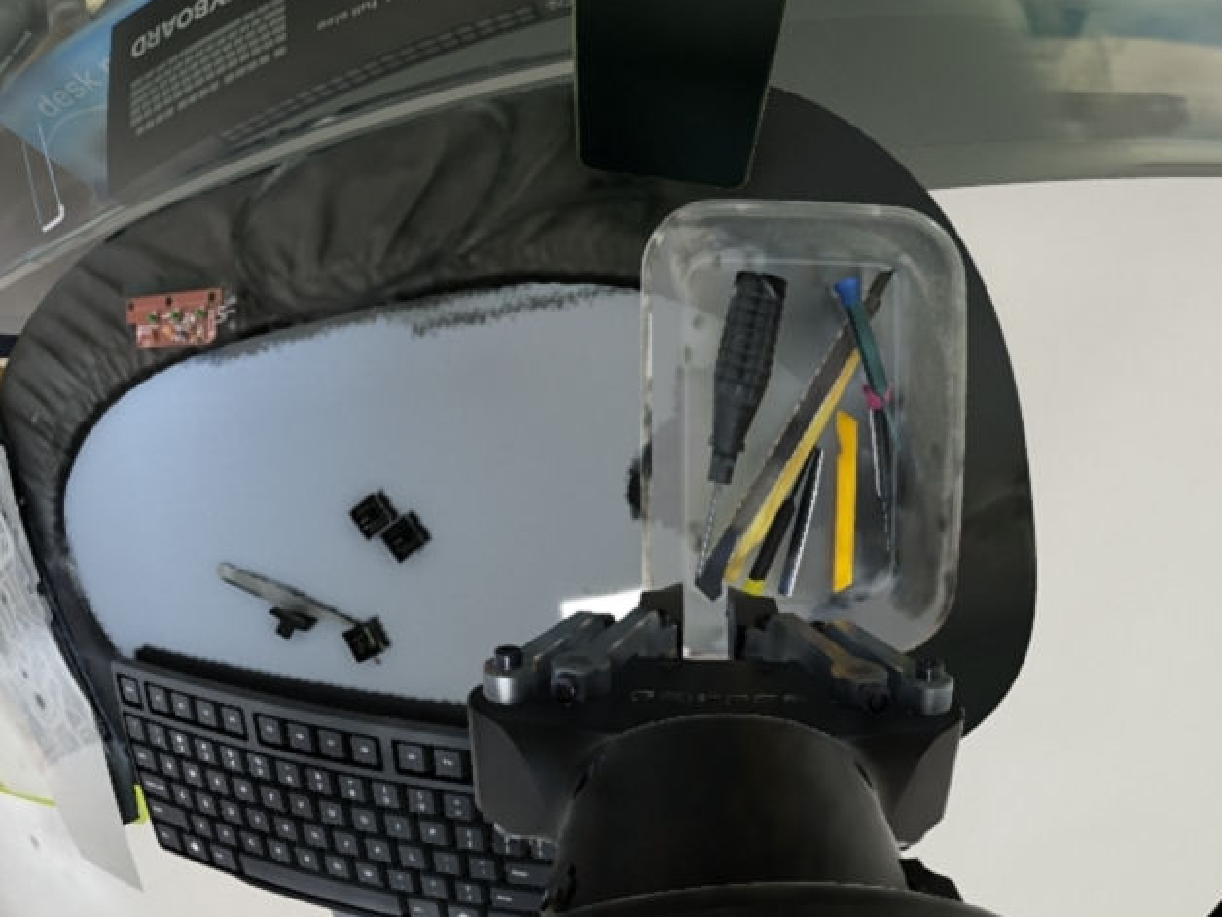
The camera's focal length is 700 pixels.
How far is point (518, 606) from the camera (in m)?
0.294
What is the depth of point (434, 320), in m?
0.284
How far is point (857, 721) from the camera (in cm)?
11.6
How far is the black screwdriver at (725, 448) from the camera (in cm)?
27.5
